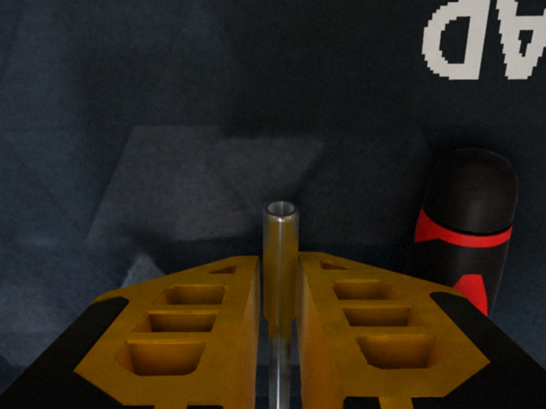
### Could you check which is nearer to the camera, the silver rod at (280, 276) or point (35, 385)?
Point (35, 385), I think.

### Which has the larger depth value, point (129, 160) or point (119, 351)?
Point (129, 160) is further.

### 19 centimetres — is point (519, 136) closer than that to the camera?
yep

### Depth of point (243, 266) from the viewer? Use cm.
Roughly 11.1 centimetres.

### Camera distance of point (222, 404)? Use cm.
6.2 centimetres or so.

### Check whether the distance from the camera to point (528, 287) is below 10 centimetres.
nope

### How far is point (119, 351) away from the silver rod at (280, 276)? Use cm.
About 4.1 centimetres, straight-line.

